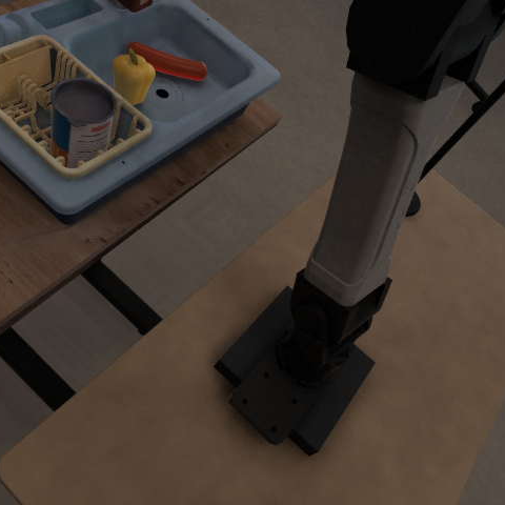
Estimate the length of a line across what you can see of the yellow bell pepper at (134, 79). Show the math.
True span ≈ 5.4 cm
Edge pixels: (113, 60), (147, 90)
Span in the image = √((147 - 113)² + (90 - 60)²) = 45 px
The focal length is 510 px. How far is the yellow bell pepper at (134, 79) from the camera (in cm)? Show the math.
Distance from the camera = focal length · true span / span in the image = 510 · 5.4 / 45 = 61.2 cm
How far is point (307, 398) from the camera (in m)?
0.55
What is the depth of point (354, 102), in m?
0.36
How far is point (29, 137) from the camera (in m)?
0.52
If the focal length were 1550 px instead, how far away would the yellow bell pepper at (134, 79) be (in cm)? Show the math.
Distance from the camera = focal length · true span / span in the image = 1550 · 5.4 / 45 = 186.0 cm
